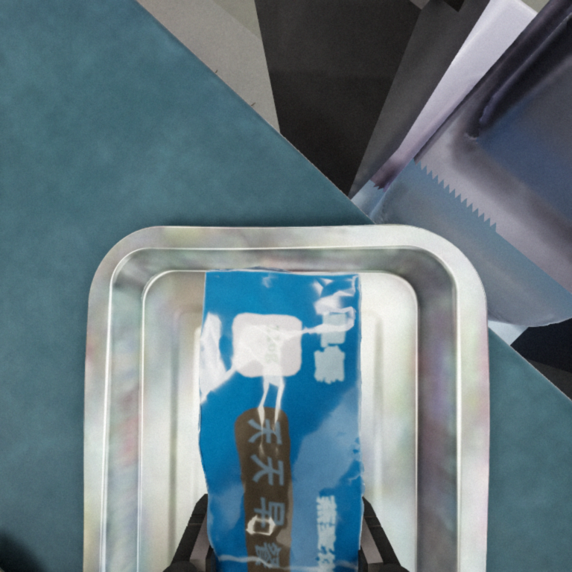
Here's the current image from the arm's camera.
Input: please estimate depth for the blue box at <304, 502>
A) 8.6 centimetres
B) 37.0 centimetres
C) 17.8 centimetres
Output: A
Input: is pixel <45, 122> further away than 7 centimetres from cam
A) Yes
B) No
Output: A
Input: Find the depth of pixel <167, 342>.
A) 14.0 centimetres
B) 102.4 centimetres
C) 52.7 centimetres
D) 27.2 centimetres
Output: A
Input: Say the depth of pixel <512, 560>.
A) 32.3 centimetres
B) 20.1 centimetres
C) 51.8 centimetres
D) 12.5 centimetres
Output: D
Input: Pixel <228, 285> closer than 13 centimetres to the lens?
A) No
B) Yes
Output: B
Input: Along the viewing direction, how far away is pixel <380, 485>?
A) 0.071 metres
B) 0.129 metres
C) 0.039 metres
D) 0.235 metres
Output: B
